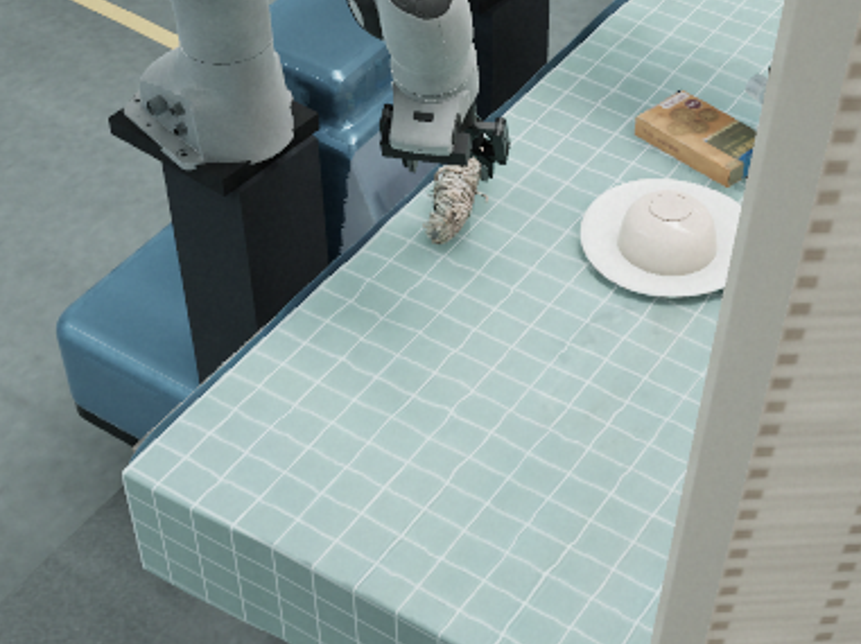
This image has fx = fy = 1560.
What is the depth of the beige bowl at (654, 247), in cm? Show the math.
Real size ≈ 11.2 cm
Opposite edges: (616, 232), (715, 232)
Apparent size = 715 − 616 = 99 px
Distance = focal length × real size ÷ apparent size = 1560 × 11.2 ÷ 99 = 176.5 cm
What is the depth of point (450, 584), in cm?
145.6
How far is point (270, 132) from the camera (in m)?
1.901
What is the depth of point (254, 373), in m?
1.662
